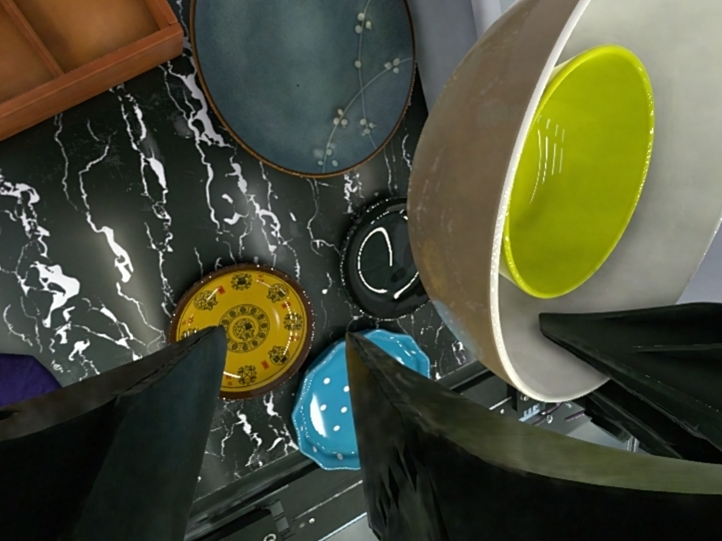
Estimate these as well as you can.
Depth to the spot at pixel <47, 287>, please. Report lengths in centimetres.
25.7 cm.
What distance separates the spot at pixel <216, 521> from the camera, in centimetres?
39.9 cm.
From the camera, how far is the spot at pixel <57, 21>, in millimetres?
218 mm.
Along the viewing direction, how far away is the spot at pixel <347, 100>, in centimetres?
34.4 cm.
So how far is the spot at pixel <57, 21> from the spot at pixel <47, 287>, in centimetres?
21.0 cm.
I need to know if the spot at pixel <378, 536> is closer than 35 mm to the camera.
No.
